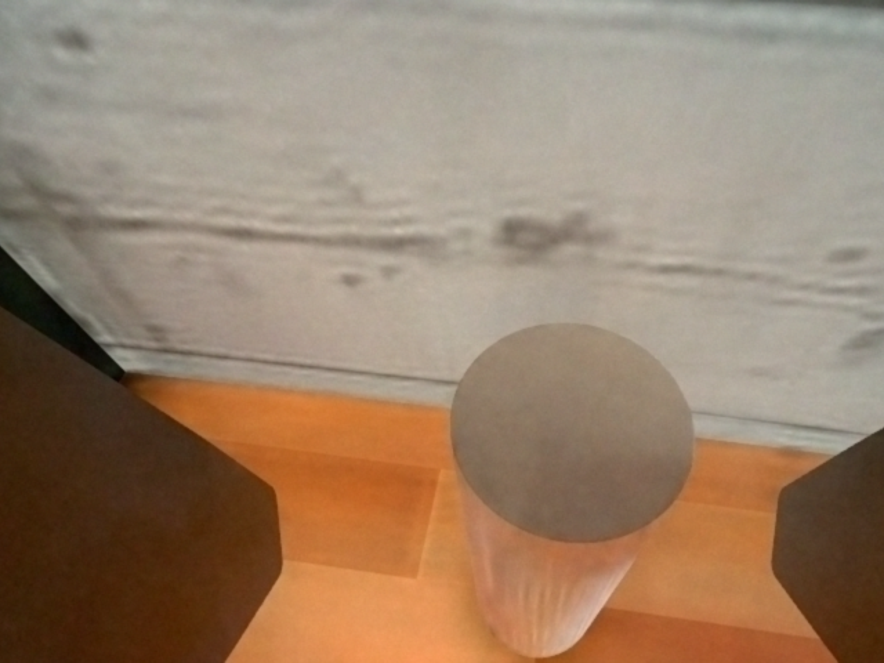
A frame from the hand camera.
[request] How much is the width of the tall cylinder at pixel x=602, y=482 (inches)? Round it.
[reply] 1
